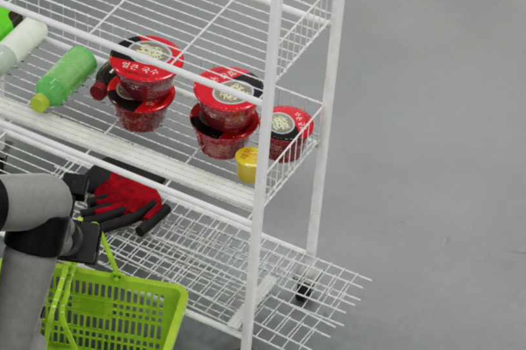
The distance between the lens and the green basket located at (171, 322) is 401 centimetres.
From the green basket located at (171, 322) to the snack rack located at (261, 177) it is 41 centimetres.
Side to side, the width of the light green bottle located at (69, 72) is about 6 centimetres.
